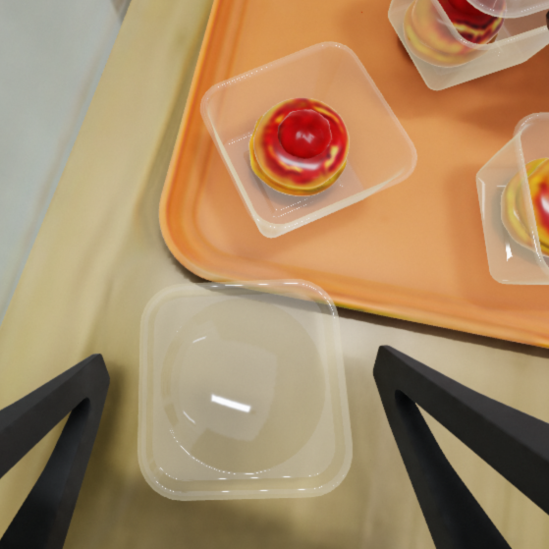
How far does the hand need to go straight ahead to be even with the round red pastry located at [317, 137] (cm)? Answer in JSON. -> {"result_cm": 5.3}
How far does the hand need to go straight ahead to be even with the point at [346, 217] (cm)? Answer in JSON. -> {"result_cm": 5.6}
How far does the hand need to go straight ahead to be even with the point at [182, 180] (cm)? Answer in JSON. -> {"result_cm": 6.1}
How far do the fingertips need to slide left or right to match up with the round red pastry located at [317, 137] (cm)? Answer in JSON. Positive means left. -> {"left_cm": -3.2}
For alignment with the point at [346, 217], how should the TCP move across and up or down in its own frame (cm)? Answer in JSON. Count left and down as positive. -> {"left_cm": -5.1, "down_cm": -3.7}
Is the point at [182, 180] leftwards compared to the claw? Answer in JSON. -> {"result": true}
